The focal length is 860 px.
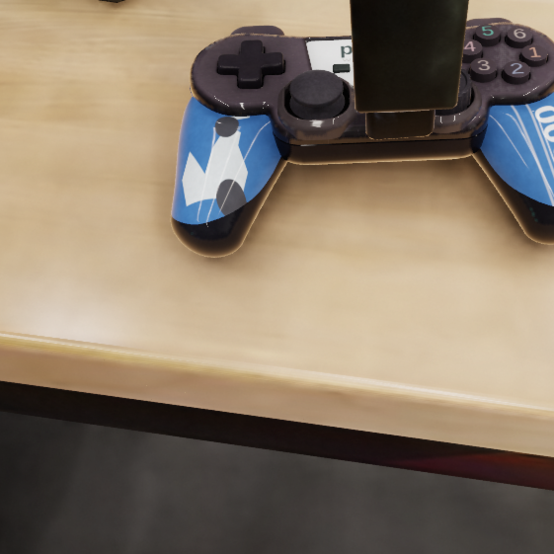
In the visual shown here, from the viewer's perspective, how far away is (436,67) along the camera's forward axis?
0.661 ft

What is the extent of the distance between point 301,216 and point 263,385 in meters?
0.07

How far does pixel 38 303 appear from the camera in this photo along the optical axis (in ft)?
1.06

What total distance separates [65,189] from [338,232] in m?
0.11

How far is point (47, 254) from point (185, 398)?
0.08 metres

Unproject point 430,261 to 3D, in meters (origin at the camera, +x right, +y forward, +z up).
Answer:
(0.057, 0.318, 0.006)

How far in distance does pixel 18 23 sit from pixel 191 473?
98.6 cm

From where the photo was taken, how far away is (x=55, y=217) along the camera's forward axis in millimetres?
345

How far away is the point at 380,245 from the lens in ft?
1.06

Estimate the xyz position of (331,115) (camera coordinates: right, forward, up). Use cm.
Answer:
(1.9, 29.5, 5.6)

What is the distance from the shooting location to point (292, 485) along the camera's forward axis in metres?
1.28

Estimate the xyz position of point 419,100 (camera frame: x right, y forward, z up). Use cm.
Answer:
(3.6, 21.1, 4.4)

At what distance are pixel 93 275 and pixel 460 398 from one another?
14.3cm

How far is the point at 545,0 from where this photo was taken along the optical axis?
39.3cm

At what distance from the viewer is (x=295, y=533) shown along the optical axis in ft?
4.08

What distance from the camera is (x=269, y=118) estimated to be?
0.30 metres

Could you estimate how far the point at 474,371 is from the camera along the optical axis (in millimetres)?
291

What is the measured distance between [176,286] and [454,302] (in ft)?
0.34
